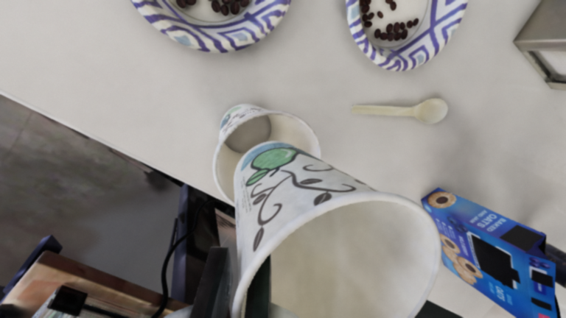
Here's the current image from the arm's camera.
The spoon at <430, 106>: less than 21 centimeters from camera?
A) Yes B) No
B) No
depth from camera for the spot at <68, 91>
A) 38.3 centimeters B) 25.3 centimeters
B) 25.3 centimeters
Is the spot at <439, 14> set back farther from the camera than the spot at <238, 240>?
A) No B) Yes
B) Yes
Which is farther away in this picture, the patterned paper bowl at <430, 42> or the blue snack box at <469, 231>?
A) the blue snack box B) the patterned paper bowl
A) the blue snack box
